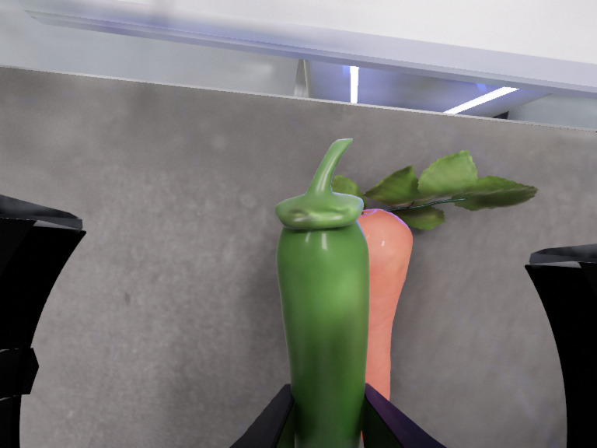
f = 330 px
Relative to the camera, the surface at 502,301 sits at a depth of 0.188 m.
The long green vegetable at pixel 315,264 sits 0.089 m from the camera.
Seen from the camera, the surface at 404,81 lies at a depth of 0.549 m.
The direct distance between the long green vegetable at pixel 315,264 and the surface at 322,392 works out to 0.043 m.
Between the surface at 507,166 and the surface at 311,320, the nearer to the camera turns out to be the surface at 311,320.
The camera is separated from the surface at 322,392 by 0.101 m.
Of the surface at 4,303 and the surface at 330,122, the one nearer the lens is the surface at 4,303.
